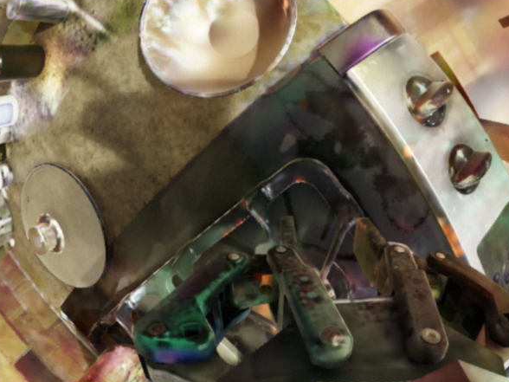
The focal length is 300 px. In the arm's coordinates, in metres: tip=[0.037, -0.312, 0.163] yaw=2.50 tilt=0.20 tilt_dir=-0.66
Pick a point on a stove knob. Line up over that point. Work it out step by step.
Stove knob: pixel (425, 93)
Going straight down, the gripper lands at: (327, 189)
Offset right in the image ≈ 0.084 m
Offset up in the image ≈ 0.088 m
Image right, in the arm's axes = (cos(yaw), sin(yaw)) = (cos(2.50), sin(2.50)) = (-0.801, 0.598)
Image up, in the arm's axes = (-sin(yaw), cos(yaw)) = (-0.598, -0.801)
Move = offset right × image right + offset up × image up = 0.084 × (-0.801, 0.598) + 0.088 × (-0.598, -0.801) = (-0.120, -0.020) m
New position = tip + move = (0.037, -0.312) + (-0.120, -0.020) = (-0.083, -0.332) m
Length of the move = √((-0.120)² + (-0.020)²) = 0.122 m
Lined up before the move (within 0.02 m)? 0.122 ≥ 0.02, so no
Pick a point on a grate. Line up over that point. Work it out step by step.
Grate: pixel (254, 205)
Going straight down, the gripper lands at: (327, 189)
Offset right in the image ≈ -0.055 m
Offset up in the image ≈ -0.010 m
Image right, in the arm's axes = (cos(yaw), sin(yaw)) = (cos(2.50), sin(2.50)) = (-0.801, 0.598)
Image up, in the arm's axes = (-sin(yaw), cos(yaw)) = (-0.598, -0.801)
Move = offset right × image right + offset up × image up = -0.055 × (-0.801, 0.598) + (-0.010) × (-0.598, -0.801) = (0.050, -0.025) m
New position = tip + move = (0.037, -0.312) + (0.050, -0.025) = (0.087, -0.337) m
Length of the move = √(0.050² + (-0.025)²) = 0.056 m
Lined up before the move (within 0.02 m)? 0.056 ≥ 0.02, so no
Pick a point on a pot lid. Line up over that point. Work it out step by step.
Pot lid: pixel (68, 236)
Going straight down, the gripper lands at: (327, 189)
Offset right in the image ≈ -0.315 m
Offset up in the image ≈ -0.077 m
Image right, in the arm's axes = (cos(yaw), sin(yaw)) = (cos(2.50), sin(2.50)) = (-0.801, 0.598)
Image up, in the arm's axes = (-sin(yaw), cos(yaw)) = (-0.598, -0.801)
Move = offset right × image right + offset up × image up = -0.315 × (-0.801, 0.598) + (-0.077) × (-0.598, -0.801) = (0.298, -0.127) m
New position = tip + move = (0.037, -0.312) + (0.298, -0.127) = (0.335, -0.439) m
Length of the move = √(0.298² + (-0.127)²) = 0.324 m
Lined up before the move (within 0.02 m)? 0.324 ≥ 0.02, so no
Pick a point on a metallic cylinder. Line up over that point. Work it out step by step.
Metallic cylinder: pixel (22, 3)
Going straight down, the gripper lands at: (327, 189)
Offset right in the image ≈ -0.293 m
Offset up in the image ≈ 0.214 m
Image right, in the arm's axes = (cos(yaw), sin(yaw)) = (cos(2.50), sin(2.50)) = (-0.801, 0.598)
Image up, in the arm's axes = (-sin(yaw), cos(yaw)) = (-0.598, -0.801)
Move = offset right × image right + offset up × image up = -0.293 × (-0.801, 0.598) + 0.214 × (-0.598, -0.801) = (0.107, -0.347) m
New position = tip + move = (0.037, -0.312) + (0.107, -0.347) = (0.144, -0.659) m
Length of the move = √(0.107² + (-0.347)²) = 0.363 m
Lined up before the move (within 0.02 m)? 0.363 ≥ 0.02, so no
